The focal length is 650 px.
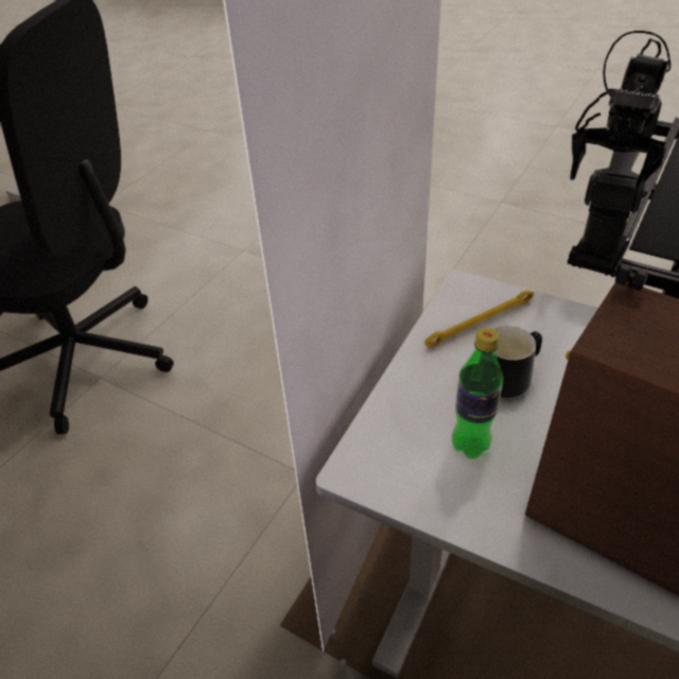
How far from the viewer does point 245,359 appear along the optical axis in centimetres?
219.3

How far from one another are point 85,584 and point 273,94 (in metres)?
1.429

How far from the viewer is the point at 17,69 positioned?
1332mm

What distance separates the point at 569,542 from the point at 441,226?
1961mm

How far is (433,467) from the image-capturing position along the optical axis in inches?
39.63

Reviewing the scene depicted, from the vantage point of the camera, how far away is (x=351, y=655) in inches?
58.35

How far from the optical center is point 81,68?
5.171 ft

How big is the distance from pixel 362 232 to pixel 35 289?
1132 mm

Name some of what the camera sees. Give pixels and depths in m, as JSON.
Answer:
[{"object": "green soda bottle", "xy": [472, 418], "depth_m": 0.937}]

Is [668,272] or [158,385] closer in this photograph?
[668,272]

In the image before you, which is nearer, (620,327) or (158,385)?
(620,327)

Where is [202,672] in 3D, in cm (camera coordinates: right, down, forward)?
(-31.0, 75.0, 147.0)

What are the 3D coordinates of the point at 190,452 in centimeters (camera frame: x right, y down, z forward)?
(-43.9, 33.3, 191.9)

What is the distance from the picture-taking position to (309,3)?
2.173ft

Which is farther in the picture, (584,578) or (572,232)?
(572,232)

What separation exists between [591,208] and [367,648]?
107.3 centimetres

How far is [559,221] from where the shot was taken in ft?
8.872

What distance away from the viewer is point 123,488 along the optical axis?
183.8 centimetres
